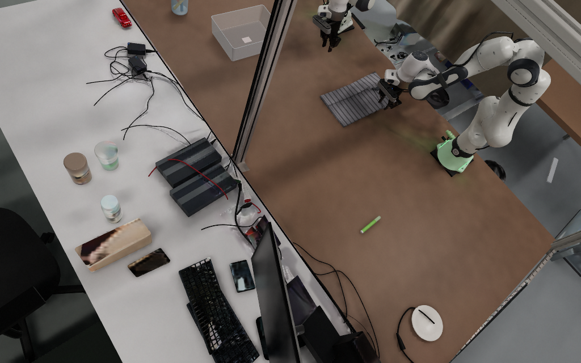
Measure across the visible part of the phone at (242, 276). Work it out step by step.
Real size ≈ 11.7 cm
Edge pixels: (238, 261), (246, 290)
Size in the image = √((246 − 238)² + (290 − 261)²) = 30 px
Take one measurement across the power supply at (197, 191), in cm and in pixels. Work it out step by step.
Real size ≈ 16.3 cm
Edge pixels: (178, 204), (212, 183)
Size in the image = √((212 − 178)² + (204 − 183)²) = 40 px
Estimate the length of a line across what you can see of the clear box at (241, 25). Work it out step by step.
Real size ≈ 26.4 cm
Edge pixels: (238, 9), (248, 57)
Size in the image = √((248 − 238)² + (57 − 9)²) = 49 px
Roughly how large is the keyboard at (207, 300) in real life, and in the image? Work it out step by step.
Real size ≈ 29.7 cm
Edge pixels: (194, 264), (223, 343)
Size in the image = √((223 − 194)² + (343 − 264)²) = 84 px
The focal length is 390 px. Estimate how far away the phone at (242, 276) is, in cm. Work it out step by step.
Distance = focal length × real size ÷ size in the image = 390 × 11.7 ÷ 30 = 152.1 cm
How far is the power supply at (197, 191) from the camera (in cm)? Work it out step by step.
Distance = focal length × real size ÷ size in the image = 390 × 16.3 ÷ 40 = 158.9 cm
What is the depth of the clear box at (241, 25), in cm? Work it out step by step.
Distance = focal length × real size ÷ size in the image = 390 × 26.4 ÷ 49 = 210.1 cm
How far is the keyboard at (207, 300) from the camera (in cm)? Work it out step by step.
Distance = focal length × real size ÷ size in the image = 390 × 29.7 ÷ 84 = 137.9 cm
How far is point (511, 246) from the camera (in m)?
1.895
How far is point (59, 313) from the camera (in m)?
1.927
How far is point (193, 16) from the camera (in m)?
2.081
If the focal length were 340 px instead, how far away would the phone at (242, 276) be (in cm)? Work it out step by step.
Distance = focal length × real size ÷ size in the image = 340 × 11.7 ÷ 30 = 132.6 cm
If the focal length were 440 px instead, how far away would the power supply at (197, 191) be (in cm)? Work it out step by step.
Distance = focal length × real size ÷ size in the image = 440 × 16.3 ÷ 40 = 179.3 cm
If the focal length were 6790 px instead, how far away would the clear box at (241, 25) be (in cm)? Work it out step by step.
Distance = focal length × real size ÷ size in the image = 6790 × 26.4 ÷ 49 = 3658.3 cm
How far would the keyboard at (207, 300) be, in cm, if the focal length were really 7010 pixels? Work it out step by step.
Distance = focal length × real size ÷ size in the image = 7010 × 29.7 ÷ 84 = 2478.5 cm
